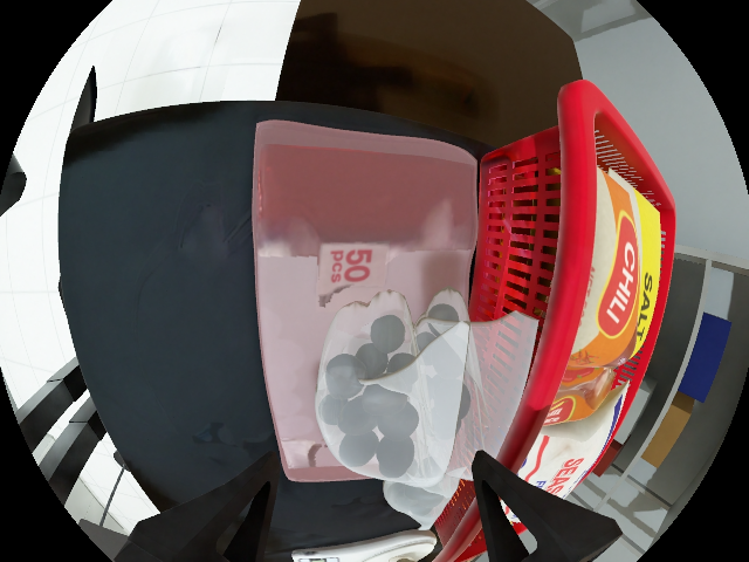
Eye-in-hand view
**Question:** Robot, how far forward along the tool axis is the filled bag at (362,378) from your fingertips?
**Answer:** About 0.029 metres.

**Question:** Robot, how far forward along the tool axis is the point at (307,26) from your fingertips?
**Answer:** About 0.180 metres.

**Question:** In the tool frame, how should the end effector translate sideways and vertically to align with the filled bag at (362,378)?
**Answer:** Move 0.007 metres to the left and 0.032 metres up.

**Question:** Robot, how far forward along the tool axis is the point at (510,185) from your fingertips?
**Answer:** About 0.077 metres.

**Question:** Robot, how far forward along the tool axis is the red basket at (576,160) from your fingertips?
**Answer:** About 0.010 metres.

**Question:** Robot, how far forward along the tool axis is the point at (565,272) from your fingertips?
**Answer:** About 0.010 metres.

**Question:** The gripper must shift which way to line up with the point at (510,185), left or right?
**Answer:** I'm going with right.

